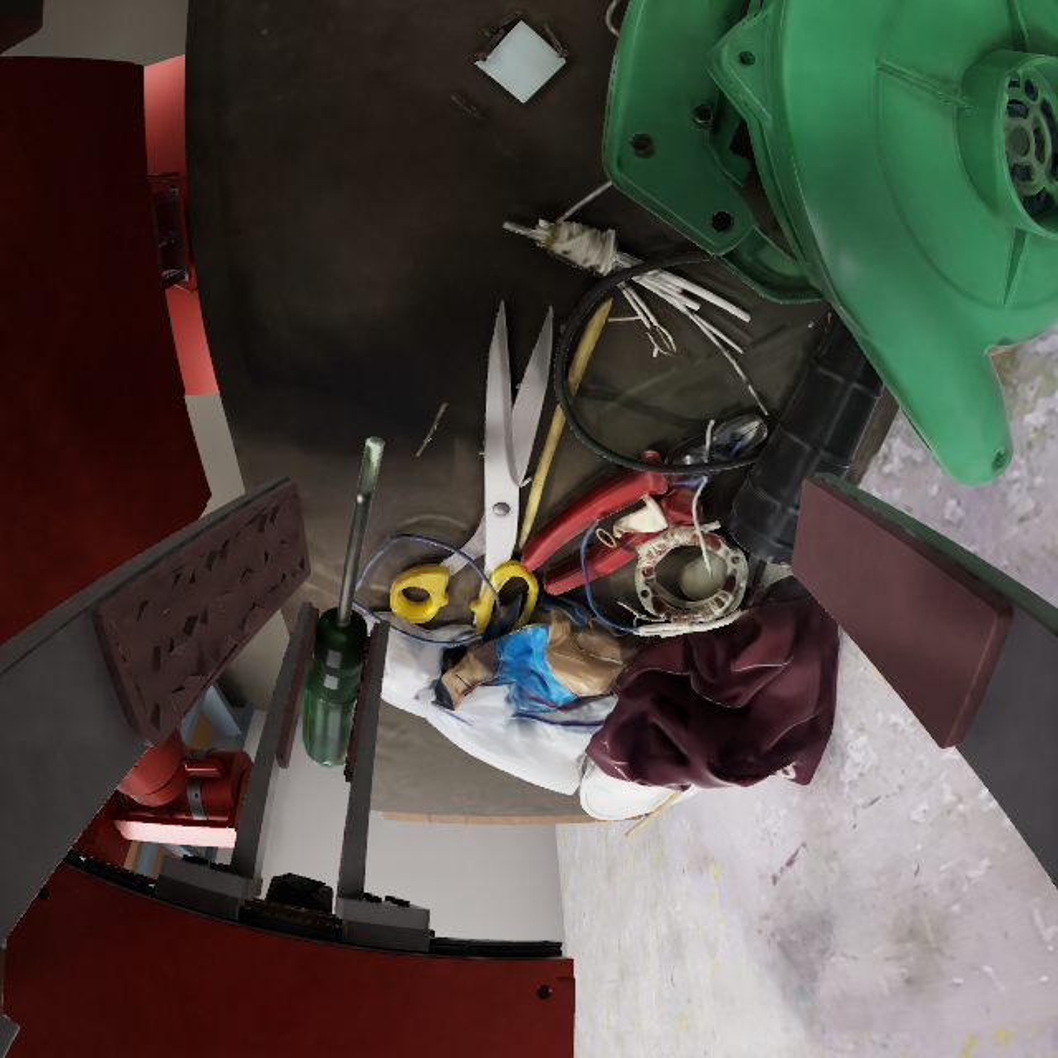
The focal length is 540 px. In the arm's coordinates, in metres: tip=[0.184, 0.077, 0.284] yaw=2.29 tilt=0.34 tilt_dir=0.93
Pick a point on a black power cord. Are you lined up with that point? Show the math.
Black power cord: pixel (688, 255)
Going straight down, the gripper lands at: (518, 268)
Error right in the image ≈ 0.094 m
Error up in the image ≈ 0.010 m
Image right, in the arm's axes = (cos(yaw), sin(yaw)) = (cos(2.29), sin(2.29)) = (-0.659, 0.752)
Image up, in the arm's axes = (-sin(yaw), cos(yaw)) = (-0.752, -0.659)
Move = error right · image right + error up · image up = 0.094 · (-0.659, 0.752) + 0.010 · (-0.752, -0.659) = (-0.069, 0.064) m
Goal = tip + move = (0.184, 0.077) + (-0.069, 0.064) = (0.115, 0.141) m
Distance to move = √((-0.069)² + 0.064²) = 0.094 m
Lined up (within 0.02 m)? 0.094 ≥ 0.02, so no
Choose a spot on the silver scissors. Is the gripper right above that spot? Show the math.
Silver scissors: pixel (514, 445)
Going straight down, the gripper lands at: (518, 268)
Error right in the image ≈ -0.007 m
Error up in the image ≈ -0.112 m
Image right, in the arm's axes = (cos(yaw), sin(yaw)) = (cos(2.29), sin(2.29)) = (-0.659, 0.752)
Image up, in the arm's axes = (-sin(yaw), cos(yaw)) = (-0.752, -0.659)
Move = error right · image right + error up · image up = -0.007 · (-0.659, 0.752) + (-0.112) · (-0.752, -0.659) = (0.089, 0.069) m
Goal = tip + move = (0.184, 0.077) + (0.089, 0.069) = (0.273, 0.146) m
Distance to move = √(0.089² + 0.069²) = 0.113 m
Lined up (within 0.02 m)? 0.113 ≥ 0.02, so no
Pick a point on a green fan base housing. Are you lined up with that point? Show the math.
Green fan base housing: pixel (680, 104)
Going straight down, the gripper lands at: (518, 268)
Error right in the image ≈ 0.064 m
Error up in the image ≈ 0.086 m
Image right, in the arm's axes = (cos(yaw), sin(yaw)) = (cos(2.29), sin(2.29)) = (-0.659, 0.752)
Image up, in the arm's axes = (-sin(yaw), cos(yaw)) = (-0.752, -0.659)
Move = error right · image right + error up · image up = 0.064 · (-0.659, 0.752) + 0.086 · (-0.752, -0.659) = (-0.107, -0.009) m
Goal = tip + move = (0.184, 0.077) + (-0.107, -0.009) = (0.077, 0.068) m
Distance to move = √((-0.107)² + (-0.009)²) = 0.107 m
Lined up (within 0.02 m)? 0.107 ≥ 0.02, so no
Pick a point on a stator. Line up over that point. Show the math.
Stator: pixel (721, 579)
Going straight down, the gripper lands at: (518, 268)
Error right in the image ≈ 0.137 m
Error up in the image ≈ -0.209 m
Image right, in the arm's axes = (cos(yaw), sin(yaw)) = (cos(2.29), sin(2.29)) = (-0.659, 0.752)
Image up, in the arm's axes = (-sin(yaw), cos(yaw)) = (-0.752, -0.659)
Move = error right · image right + error up · image up = 0.137 · (-0.659, 0.752) + (-0.209) · (-0.752, -0.659) = (0.067, 0.241) m
Goal = tip + move = (0.184, 0.077) + (0.067, 0.241) = (0.251, 0.318) m
Distance to move = √(0.067² + 0.241²) = 0.250 m
Lined up before moving (within 0.02 m)? 0.250 ≥ 0.02, so no
